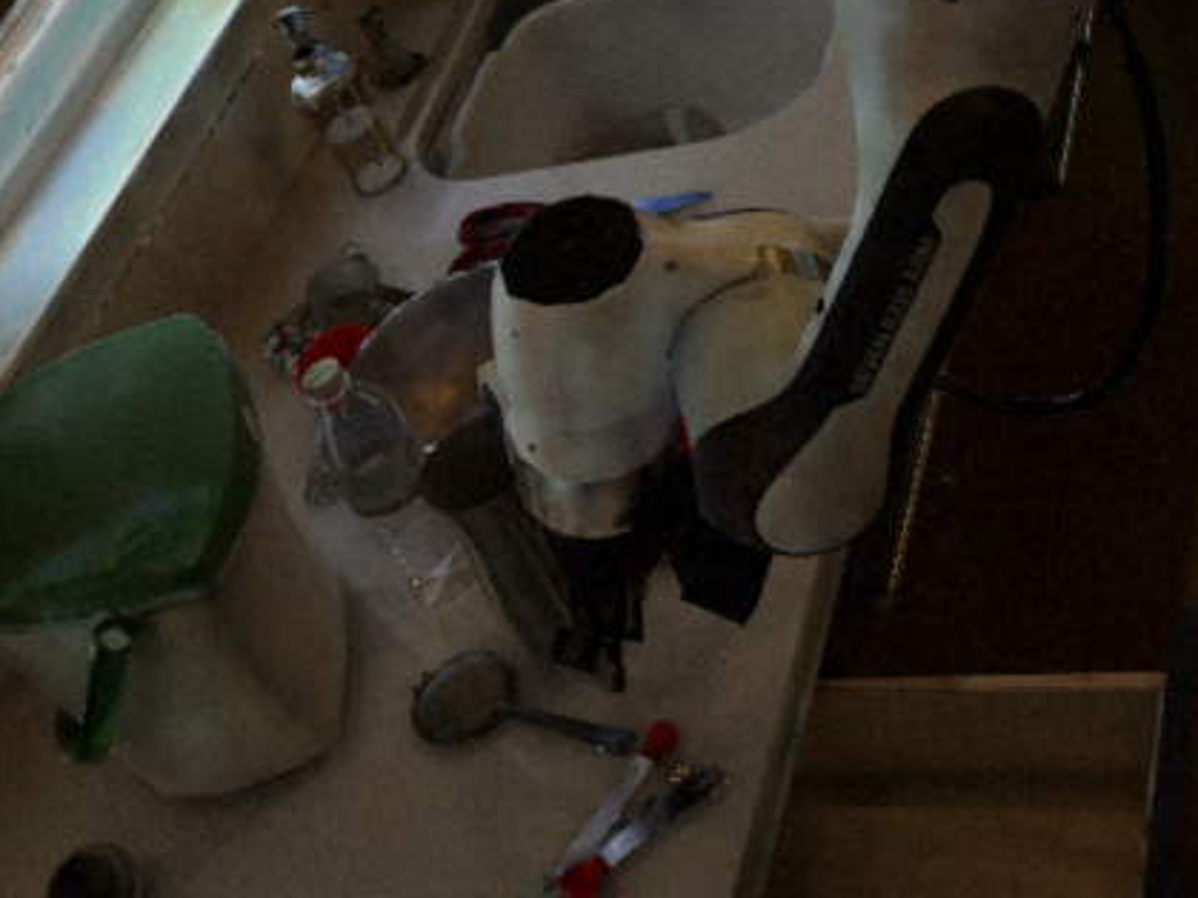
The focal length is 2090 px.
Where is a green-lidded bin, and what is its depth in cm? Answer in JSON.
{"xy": [201, 636], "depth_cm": 125.2}
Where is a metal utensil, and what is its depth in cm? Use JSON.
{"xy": [464, 716], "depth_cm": 130.8}
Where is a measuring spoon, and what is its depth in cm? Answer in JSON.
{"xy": [641, 827], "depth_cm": 118.7}
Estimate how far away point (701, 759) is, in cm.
121.9
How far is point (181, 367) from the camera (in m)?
1.36
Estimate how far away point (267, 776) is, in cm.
135.5
